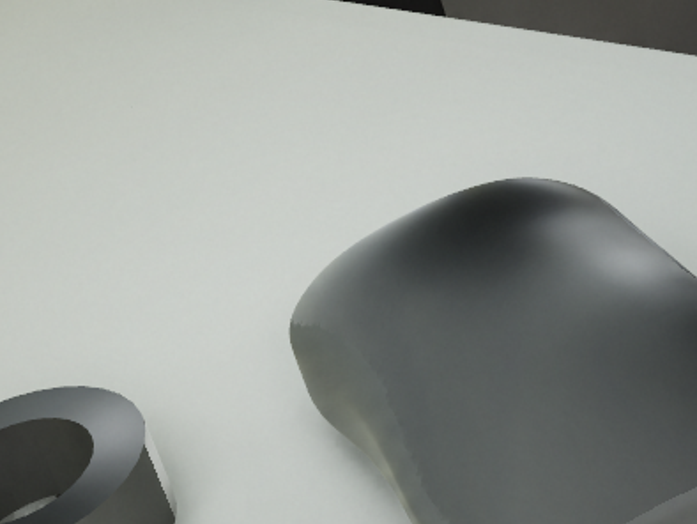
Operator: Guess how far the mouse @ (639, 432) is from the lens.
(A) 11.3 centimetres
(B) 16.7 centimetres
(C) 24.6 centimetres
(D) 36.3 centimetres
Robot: D
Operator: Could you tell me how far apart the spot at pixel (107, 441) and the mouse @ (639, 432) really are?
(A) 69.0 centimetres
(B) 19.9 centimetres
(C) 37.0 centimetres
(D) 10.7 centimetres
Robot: D
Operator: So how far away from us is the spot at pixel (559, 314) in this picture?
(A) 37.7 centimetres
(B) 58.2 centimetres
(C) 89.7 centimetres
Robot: A
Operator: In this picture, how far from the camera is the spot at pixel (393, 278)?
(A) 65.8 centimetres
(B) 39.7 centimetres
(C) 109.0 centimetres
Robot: B
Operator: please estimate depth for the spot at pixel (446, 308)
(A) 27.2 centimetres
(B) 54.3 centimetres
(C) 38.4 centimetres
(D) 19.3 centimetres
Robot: C
